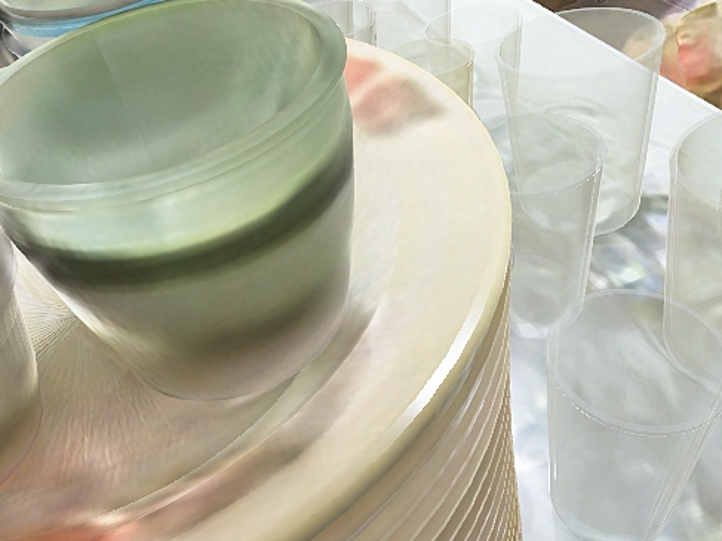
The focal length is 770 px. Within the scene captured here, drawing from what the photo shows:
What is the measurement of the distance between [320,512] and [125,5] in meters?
0.436

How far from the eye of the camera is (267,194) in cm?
11.7

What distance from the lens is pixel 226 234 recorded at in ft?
0.381

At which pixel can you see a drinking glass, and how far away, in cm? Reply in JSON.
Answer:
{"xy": [608, 478], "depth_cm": 24.8}

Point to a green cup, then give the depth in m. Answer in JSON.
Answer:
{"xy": [143, 111], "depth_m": 0.158}

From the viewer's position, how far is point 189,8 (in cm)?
15.2

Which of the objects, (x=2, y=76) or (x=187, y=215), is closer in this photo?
(x=187, y=215)

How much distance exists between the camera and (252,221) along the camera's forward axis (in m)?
0.118

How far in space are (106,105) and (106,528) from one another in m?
0.084

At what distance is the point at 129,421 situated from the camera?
153 millimetres

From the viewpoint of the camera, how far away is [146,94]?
15.8 cm

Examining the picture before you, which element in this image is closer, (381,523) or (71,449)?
(381,523)

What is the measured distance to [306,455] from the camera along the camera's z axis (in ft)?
0.369

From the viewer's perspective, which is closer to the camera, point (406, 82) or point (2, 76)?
point (2, 76)

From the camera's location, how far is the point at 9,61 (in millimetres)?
709

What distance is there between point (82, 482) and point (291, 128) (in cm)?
8.0

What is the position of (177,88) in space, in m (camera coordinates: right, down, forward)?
(-0.038, -0.038, 0.159)

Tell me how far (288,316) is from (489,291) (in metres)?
0.034

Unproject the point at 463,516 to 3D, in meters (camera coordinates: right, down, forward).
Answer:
(0.019, 0.046, 0.145)
